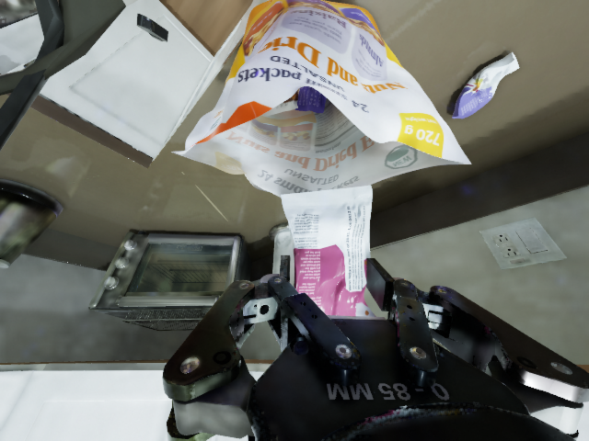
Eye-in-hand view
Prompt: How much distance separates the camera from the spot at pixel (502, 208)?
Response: 52.0 cm

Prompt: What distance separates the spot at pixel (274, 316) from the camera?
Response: 11.6 cm

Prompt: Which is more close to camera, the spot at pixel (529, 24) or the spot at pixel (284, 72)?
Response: the spot at pixel (284, 72)

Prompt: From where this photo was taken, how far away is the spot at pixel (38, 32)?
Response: 48.9 cm

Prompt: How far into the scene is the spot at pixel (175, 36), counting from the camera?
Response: 83.5 cm

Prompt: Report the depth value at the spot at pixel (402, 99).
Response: 18.9 cm

